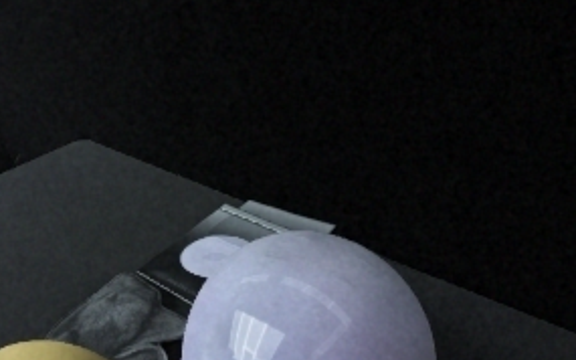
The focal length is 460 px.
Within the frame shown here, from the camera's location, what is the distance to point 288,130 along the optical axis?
3.246 ft

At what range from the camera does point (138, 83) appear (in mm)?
1198

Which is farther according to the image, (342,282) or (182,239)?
(182,239)

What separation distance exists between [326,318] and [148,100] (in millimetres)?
1063

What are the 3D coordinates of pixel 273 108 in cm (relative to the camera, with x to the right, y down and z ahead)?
(-4.6, -15.0, 98.5)

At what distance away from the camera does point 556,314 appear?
85.1cm

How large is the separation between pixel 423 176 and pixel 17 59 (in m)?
1.45

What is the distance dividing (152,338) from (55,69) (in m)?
1.29

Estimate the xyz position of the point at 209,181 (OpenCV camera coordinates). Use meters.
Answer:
(-0.227, 0.003, 1.205)

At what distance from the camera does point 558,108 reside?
28.34 inches

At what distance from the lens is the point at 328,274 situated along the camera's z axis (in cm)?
29.0

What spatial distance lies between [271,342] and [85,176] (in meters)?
0.56

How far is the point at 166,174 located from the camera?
715mm

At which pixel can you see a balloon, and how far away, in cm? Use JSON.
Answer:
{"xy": [288, 312], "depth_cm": 27.1}

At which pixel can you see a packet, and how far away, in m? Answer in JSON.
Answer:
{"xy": [253, 207], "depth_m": 0.630}

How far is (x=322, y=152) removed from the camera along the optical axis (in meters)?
0.97

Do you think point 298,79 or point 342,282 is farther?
point 298,79

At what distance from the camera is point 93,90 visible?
1329 millimetres
